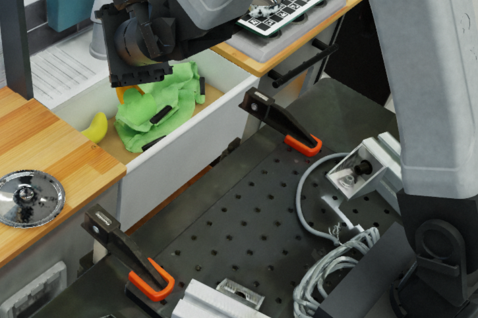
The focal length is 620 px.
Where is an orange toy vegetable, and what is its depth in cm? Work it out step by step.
Position in the image: (130, 101)
Endpoints: (119, 108), (155, 102)
Span in pixels = sqrt((155 - 119)^2 + (108 - 102)^2) = 36 px
Real span: about 4.7 cm
Depth = focal length * real span / span in pixels = 620 * 4.7 / 36 = 80.9 cm
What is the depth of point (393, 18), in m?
0.418
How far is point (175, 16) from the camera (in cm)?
57.9
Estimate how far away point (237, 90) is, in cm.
102.4
